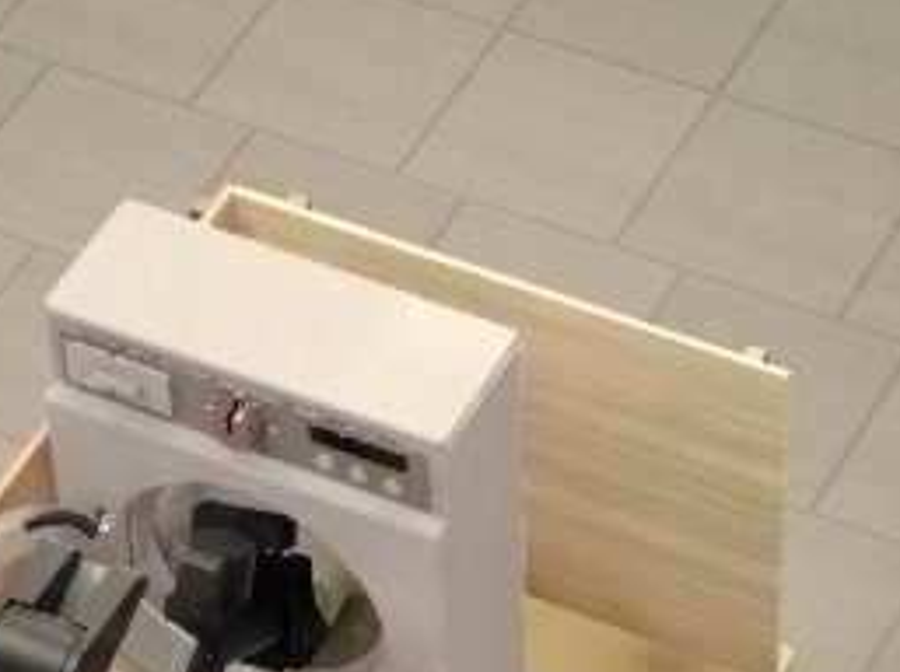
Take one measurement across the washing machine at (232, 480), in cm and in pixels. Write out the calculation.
Real size ~ 43.3 cm
Edges: (49, 418), (524, 579)
Apparent size = sqrt((524 - 49)**2 + (579 - 418)**2) = 502 px
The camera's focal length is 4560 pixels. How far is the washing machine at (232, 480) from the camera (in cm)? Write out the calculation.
Distance = focal length * real size / apparent size = 4560 * 43.3 / 502 = 393.3 cm
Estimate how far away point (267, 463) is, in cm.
379.5
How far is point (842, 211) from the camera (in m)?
5.702
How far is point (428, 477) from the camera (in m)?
3.704
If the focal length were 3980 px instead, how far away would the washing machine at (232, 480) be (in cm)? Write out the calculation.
Distance = focal length * real size / apparent size = 3980 * 43.3 / 502 = 343.3 cm
